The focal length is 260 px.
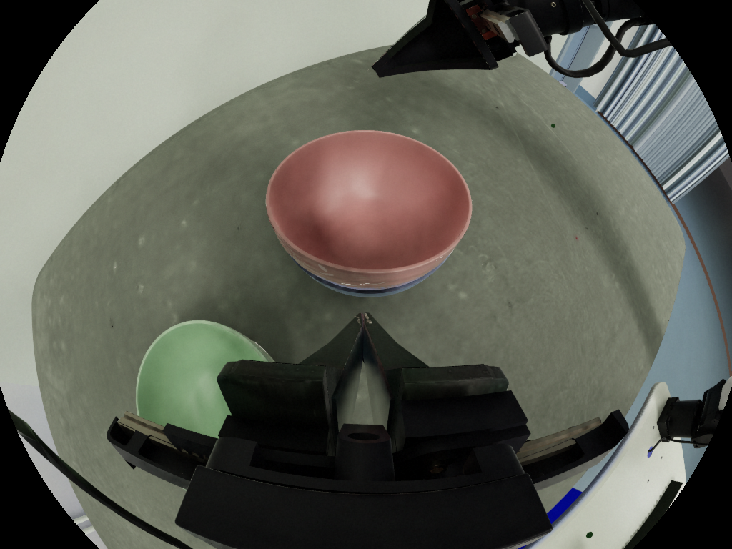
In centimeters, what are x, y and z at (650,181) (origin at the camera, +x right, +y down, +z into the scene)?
(67.7, -22.1, 33.3)

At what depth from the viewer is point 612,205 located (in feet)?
0.974

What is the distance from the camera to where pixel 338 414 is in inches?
2.73

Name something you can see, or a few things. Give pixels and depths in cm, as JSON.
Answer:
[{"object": "red bowl", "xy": [399, 231], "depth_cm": 23.9}]

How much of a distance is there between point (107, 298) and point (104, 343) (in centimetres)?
6.3

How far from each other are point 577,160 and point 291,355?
0.522 meters

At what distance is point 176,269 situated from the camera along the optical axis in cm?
25.5

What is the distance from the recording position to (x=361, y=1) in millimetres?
297

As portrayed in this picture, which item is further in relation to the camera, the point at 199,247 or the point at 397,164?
the point at 199,247

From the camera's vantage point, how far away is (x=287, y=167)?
0.192m

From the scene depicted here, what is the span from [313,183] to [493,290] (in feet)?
0.677

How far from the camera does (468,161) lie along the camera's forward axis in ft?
1.000

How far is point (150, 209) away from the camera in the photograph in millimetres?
283

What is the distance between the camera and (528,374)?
0.731 feet

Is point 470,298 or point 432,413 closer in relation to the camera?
point 432,413

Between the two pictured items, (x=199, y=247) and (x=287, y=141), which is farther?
(x=287, y=141)

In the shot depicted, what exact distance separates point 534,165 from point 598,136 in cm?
29.9

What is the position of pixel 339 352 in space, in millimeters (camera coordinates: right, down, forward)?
(-9, 27, 89)
